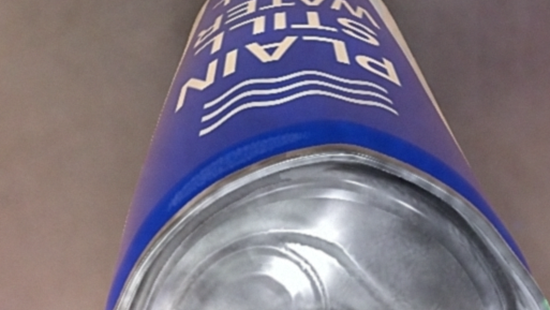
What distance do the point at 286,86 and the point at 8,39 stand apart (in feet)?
0.424

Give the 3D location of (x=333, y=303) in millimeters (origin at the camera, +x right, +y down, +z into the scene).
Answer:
(7, 17, 105)

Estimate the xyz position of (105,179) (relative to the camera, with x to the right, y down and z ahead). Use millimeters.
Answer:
(-44, 6, 243)

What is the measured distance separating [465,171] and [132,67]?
13.4 cm

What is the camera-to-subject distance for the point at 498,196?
0.804 feet

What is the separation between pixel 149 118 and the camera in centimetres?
23.7

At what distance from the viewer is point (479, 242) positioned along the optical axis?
0.109m

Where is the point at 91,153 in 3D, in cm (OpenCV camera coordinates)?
(-4.7, 0.0, 24.0)

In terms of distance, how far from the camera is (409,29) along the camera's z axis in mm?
228

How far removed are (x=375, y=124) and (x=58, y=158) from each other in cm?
15.0

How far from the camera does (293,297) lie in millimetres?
105

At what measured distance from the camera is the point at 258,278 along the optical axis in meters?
0.105

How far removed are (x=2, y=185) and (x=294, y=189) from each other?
0.158 meters

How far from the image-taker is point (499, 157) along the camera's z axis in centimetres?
24.1

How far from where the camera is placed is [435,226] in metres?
0.104

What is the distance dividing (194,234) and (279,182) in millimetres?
11

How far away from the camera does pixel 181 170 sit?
111mm
